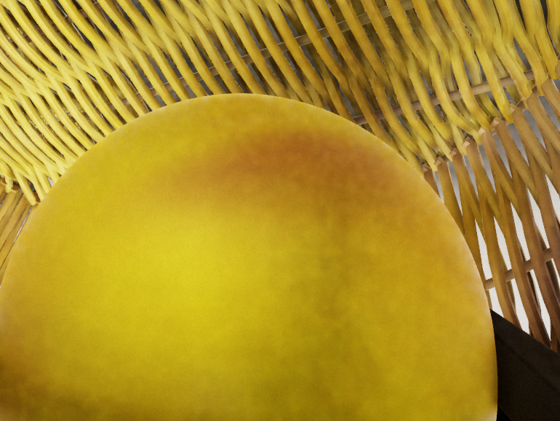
Need to know the nearer one: pixel (249, 250) or pixel (460, 56).
A. pixel (249, 250) B. pixel (460, 56)
=> A.
Need to know the nearer one: pixel (132, 76) or pixel (451, 4).
A. pixel (132, 76) B. pixel (451, 4)
=> B.
Need to know the nearer one: pixel (424, 218) or pixel (90, 82).
A. pixel (90, 82) B. pixel (424, 218)
=> B.
Measure pixel (446, 111) to pixel (249, 250), straight line.
A. 8.2cm B. 19.7cm C. 5.3cm D. 12.7cm
=> D.
distance pixel (90, 82) and pixel (424, 218)
A. 30.2cm B. 14.9cm
=> B.
How far away from the viewer does pixel (446, 111) sit?
A. 57.1cm B. 32.7cm C. 18.7cm
=> C.
How far apart, point to point, are pixel (451, 4) and pixel (460, 56), in centimeters?
=> 1.8cm
